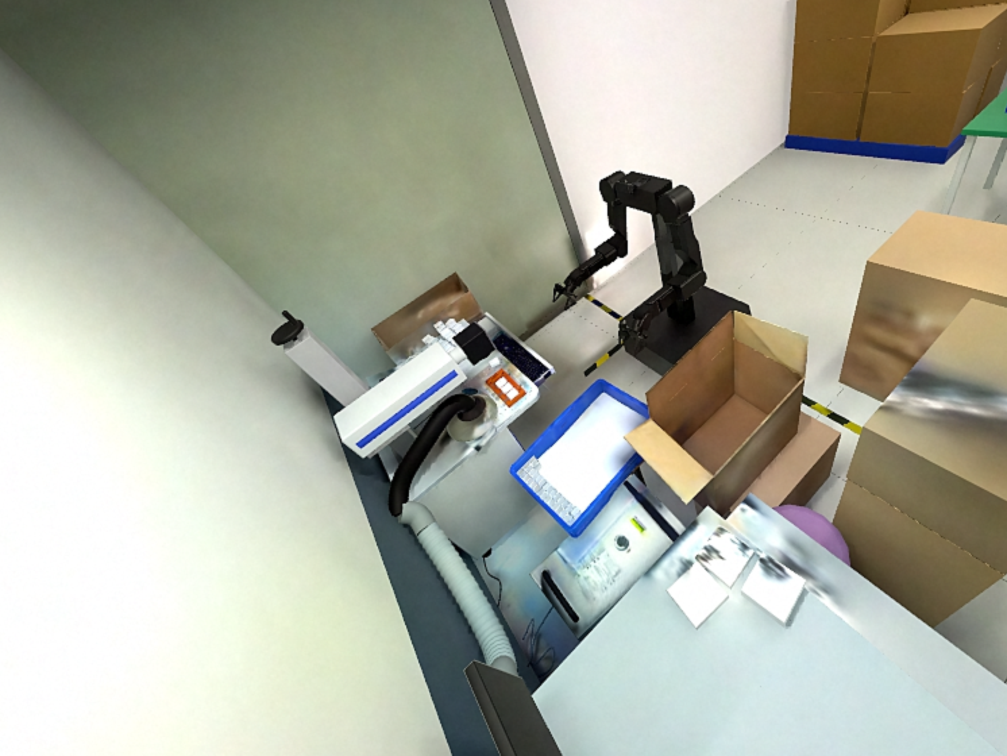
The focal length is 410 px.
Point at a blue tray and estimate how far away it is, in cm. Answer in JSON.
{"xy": [593, 465], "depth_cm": 178.6}
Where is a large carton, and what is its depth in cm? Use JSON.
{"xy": [735, 385], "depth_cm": 186.0}
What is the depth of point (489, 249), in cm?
270.4
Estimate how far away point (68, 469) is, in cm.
55.3
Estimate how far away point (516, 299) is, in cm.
300.4
